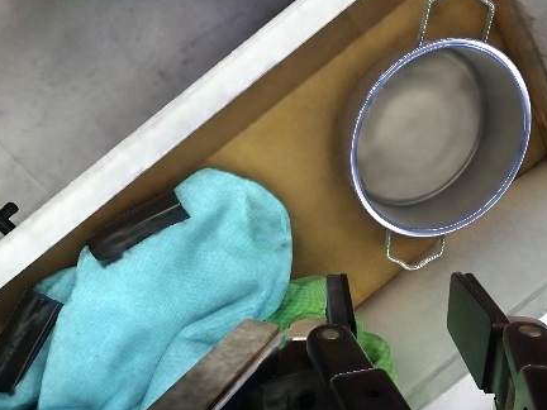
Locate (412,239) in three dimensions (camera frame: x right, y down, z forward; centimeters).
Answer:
(8.4, 2.1, 29.7)

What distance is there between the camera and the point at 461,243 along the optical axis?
28.7 cm

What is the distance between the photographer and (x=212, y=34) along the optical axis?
0.70m

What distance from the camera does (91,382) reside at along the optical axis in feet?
0.80

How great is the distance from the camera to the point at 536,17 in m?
0.23

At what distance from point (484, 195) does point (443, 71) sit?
6.9 centimetres

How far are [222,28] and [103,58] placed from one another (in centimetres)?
16.2

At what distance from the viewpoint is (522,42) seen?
25.7cm

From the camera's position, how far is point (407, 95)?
257 millimetres

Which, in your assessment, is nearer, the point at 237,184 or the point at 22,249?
the point at 22,249

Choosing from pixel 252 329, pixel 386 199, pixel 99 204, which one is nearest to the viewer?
pixel 252 329

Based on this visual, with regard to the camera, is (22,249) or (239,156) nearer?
(22,249)

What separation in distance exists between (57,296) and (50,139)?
1.694 ft

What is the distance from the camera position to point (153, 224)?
24.3cm

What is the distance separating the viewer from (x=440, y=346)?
0.23 metres

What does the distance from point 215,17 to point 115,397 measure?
576mm

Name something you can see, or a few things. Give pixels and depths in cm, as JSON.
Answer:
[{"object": "gray pot", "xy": [419, 171], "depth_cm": 27.6}]

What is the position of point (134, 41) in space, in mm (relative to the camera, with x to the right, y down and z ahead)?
(-182, -217, 691)
